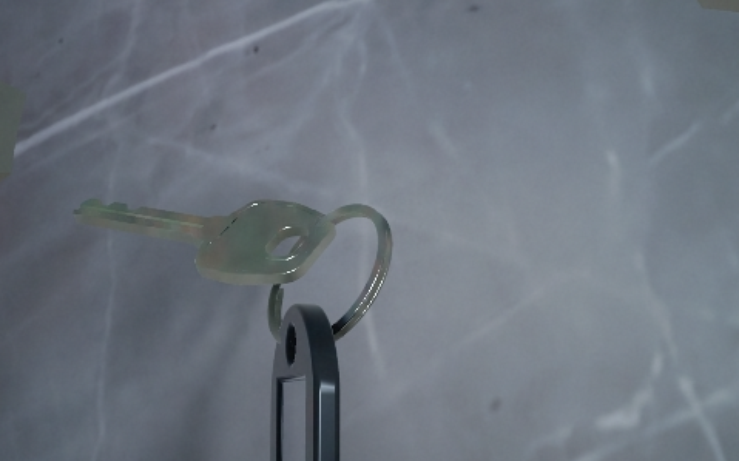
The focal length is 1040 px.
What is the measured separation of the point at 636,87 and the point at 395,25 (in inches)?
1.74

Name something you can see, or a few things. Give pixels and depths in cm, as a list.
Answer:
- black key tag (309, 383): 10.6 cm

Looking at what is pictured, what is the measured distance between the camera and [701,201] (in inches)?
6.40

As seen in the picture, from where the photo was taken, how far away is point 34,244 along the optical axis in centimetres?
17.9

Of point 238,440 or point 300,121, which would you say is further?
point 300,121

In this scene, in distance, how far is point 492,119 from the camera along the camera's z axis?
0.175 metres

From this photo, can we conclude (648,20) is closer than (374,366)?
No

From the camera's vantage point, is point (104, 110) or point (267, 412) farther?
point (104, 110)

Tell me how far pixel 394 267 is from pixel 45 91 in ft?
0.250

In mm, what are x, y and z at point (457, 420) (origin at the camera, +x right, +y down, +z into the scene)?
(13, 28, 153)

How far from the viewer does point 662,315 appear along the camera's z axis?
0.155 metres

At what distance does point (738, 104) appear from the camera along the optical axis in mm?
169

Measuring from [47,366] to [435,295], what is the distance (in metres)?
0.064

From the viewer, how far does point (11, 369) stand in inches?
6.65

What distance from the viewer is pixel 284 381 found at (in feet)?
0.391

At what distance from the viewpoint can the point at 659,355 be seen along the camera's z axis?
153 millimetres

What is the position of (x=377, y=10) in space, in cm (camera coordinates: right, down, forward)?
(0.1, -4.0, 19.0)
